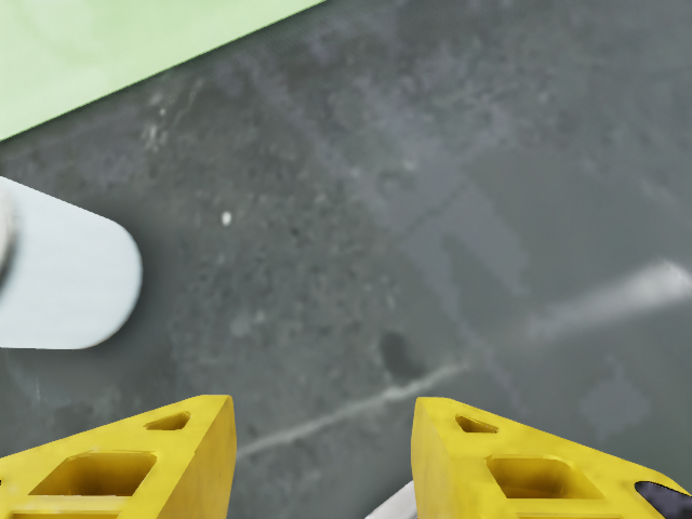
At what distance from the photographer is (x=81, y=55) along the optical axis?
9.69 inches

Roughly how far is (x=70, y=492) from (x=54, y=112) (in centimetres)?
21.3

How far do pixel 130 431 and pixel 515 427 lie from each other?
5.3 centimetres

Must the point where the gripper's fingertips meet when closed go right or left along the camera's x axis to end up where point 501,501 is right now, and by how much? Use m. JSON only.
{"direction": "right", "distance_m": 0.020}

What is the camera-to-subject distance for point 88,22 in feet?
0.82

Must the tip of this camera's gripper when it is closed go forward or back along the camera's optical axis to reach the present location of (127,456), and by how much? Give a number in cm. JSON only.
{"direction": "back", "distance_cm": 2.5}

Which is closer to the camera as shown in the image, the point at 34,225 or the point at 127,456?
the point at 127,456

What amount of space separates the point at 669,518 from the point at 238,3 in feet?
0.76

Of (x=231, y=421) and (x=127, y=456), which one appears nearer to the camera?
(x=127, y=456)

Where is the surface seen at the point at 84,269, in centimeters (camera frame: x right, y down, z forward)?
(-8.2, 0.3, 18.1)

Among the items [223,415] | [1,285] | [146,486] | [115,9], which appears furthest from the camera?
[115,9]

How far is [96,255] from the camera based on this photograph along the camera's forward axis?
0.614 feet

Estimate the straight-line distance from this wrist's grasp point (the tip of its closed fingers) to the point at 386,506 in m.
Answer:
0.09

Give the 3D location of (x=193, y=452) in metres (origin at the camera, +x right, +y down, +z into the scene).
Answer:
(-0.019, 0.024, 0.071)

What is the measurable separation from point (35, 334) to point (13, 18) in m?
0.17

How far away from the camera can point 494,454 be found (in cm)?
7.3

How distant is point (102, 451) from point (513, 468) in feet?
0.17

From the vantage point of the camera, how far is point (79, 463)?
71 mm

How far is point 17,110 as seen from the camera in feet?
0.81

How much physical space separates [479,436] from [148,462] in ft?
0.14

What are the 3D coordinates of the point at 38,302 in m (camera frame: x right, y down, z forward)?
(-0.089, 0.012, 0.166)

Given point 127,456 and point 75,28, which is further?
point 75,28

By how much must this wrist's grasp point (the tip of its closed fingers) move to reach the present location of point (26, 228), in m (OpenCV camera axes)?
(-0.084, -0.036, 0.061)

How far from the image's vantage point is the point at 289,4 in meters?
0.23

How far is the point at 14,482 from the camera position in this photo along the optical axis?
64 millimetres

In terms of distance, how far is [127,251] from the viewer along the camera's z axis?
0.21 meters

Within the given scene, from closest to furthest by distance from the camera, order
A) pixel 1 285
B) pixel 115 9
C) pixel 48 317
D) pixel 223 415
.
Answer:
pixel 223 415 → pixel 1 285 → pixel 48 317 → pixel 115 9
